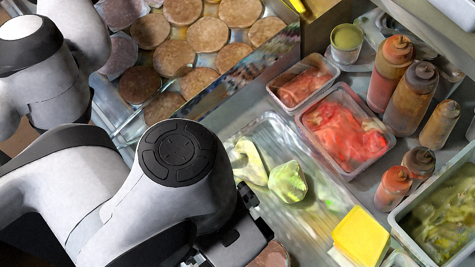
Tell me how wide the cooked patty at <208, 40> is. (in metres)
0.10

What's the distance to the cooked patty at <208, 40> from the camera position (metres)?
1.27

